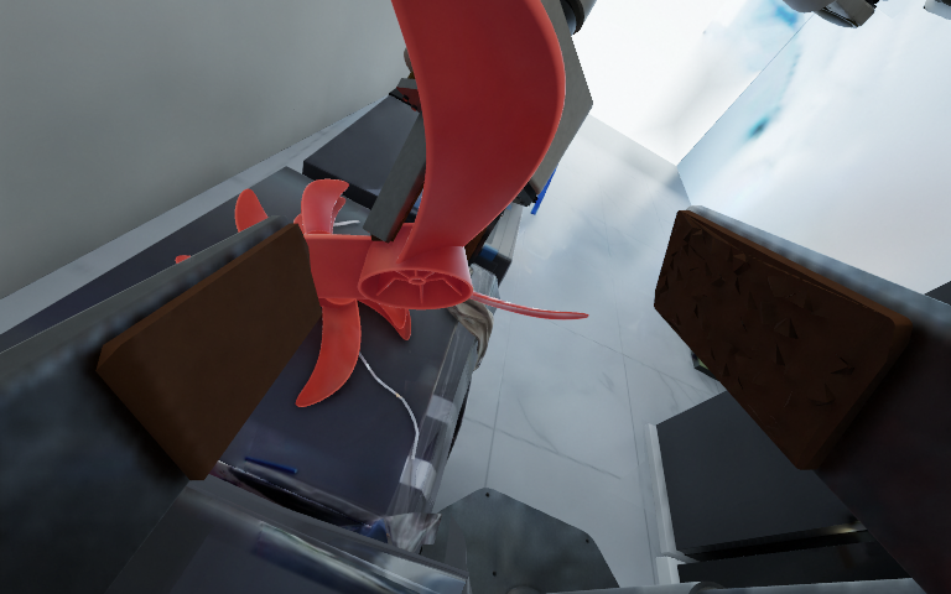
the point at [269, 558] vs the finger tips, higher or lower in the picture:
lower
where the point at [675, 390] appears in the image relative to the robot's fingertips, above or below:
below
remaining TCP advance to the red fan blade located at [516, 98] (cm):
6
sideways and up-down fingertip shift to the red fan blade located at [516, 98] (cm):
right: 1, up: 4
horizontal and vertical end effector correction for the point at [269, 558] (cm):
left: 19, down: 33
